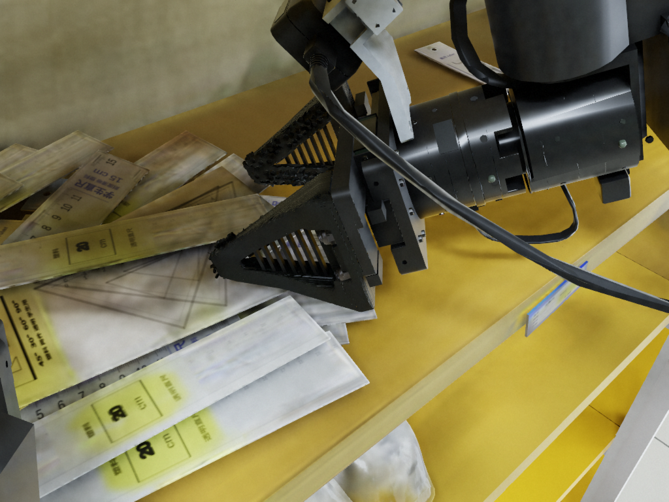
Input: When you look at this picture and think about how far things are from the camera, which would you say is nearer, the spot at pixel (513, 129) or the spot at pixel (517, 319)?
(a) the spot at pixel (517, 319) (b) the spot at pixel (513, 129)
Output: b
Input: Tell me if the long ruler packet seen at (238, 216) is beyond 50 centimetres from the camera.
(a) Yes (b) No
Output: b
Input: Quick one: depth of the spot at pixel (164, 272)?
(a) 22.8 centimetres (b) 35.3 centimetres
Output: b
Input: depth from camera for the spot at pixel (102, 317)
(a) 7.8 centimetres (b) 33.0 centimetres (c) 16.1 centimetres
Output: b
